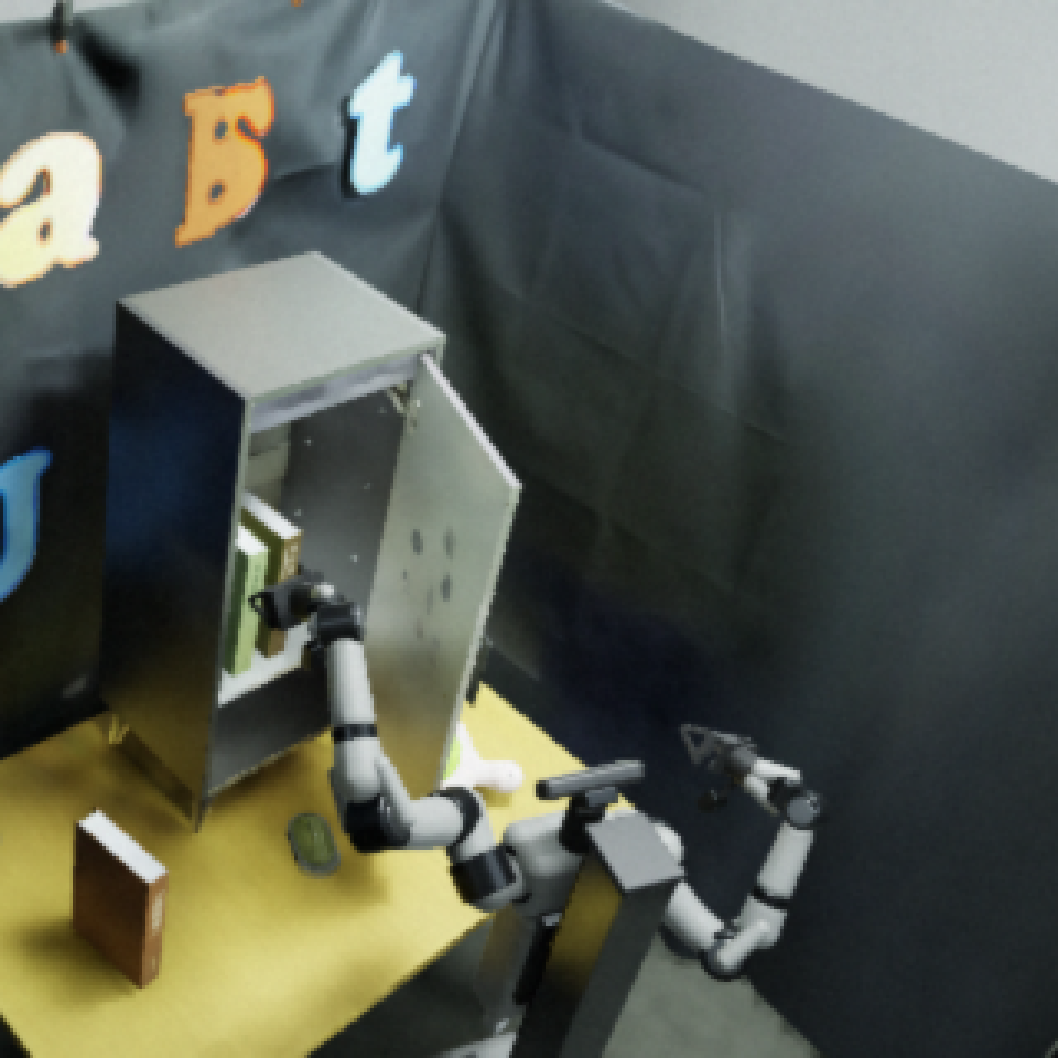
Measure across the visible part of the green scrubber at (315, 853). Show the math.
True span ≈ 13.1 cm
Opposite edges: (302, 813), (324, 878)
Apparent span = √((324 - 302)² + (878 - 813)²) = 69 px
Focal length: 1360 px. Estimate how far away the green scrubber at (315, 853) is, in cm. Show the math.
Depth = focal length · true span / apparent span = 1360 · 13.1 / 69 = 258.2 cm
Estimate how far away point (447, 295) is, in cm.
309.2
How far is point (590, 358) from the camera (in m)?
2.90
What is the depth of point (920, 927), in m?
2.93
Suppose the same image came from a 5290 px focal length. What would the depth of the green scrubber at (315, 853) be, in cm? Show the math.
Depth = focal length · true span / apparent span = 5290 · 13.1 / 69 = 1004.3 cm
